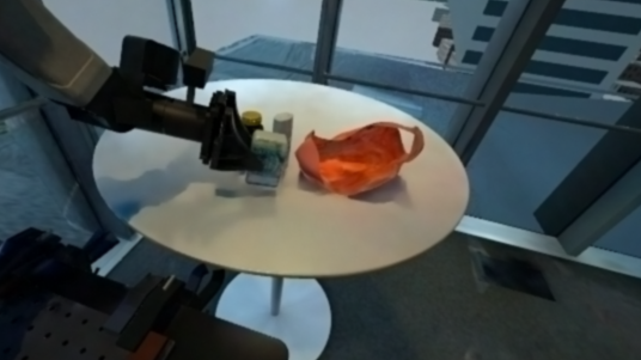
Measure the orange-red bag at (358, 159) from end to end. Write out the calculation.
True size ≈ 22.7 cm
Edges: (299, 166), (420, 152)
Size in the image = √((420 − 299)² + (166 − 152)²) = 122 px
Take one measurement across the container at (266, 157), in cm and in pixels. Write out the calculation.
True size ≈ 9.8 cm
Edges: (261, 186), (272, 131)
Size in the image = √((272 − 261)² + (186 − 131)²) = 56 px
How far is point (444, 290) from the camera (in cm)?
159.6
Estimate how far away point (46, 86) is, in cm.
25.2
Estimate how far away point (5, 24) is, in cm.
20.7
